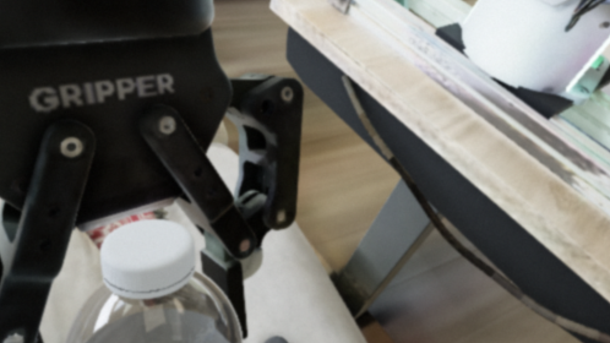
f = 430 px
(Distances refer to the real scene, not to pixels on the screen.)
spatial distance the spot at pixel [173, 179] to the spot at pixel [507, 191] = 15.7 inches
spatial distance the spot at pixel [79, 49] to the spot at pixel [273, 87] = 2.5 inches
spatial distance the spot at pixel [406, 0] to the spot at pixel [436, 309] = 33.1 inches
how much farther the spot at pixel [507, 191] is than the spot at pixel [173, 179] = 12.2 inches
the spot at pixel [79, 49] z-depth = 4.3 inches
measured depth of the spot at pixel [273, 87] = 6.0 inches
